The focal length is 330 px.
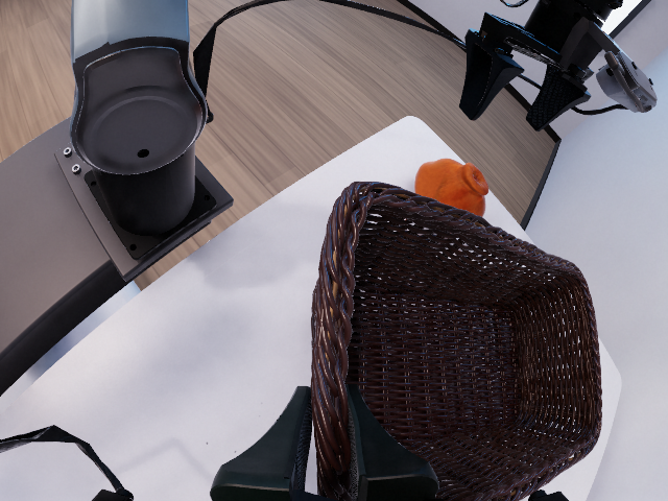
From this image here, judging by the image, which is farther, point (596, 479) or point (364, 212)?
point (596, 479)

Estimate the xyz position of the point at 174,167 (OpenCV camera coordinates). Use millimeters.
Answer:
(-91, -48, 169)

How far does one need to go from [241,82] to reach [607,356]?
5.352ft

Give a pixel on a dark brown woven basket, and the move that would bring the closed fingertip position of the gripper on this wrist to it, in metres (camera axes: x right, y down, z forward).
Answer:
[406,405], offset (0.056, 0.045, 0.078)

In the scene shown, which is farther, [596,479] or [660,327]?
[660,327]

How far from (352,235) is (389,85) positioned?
1.87m

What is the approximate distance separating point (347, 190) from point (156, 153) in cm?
9.8

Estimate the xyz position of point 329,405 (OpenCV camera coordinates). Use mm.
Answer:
(-2, 63, 123)

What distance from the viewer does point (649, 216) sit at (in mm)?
632

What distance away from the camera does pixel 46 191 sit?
0.21m

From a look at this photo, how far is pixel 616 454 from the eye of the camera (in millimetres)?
302

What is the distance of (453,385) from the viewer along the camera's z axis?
0.833 ft

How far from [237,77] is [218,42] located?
1.125ft

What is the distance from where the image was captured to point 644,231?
2.040ft

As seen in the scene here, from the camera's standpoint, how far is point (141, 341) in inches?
8.37

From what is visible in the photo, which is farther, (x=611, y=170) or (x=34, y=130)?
(x=611, y=170)

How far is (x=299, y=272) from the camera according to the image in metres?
0.28

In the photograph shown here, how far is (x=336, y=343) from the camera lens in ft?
0.46
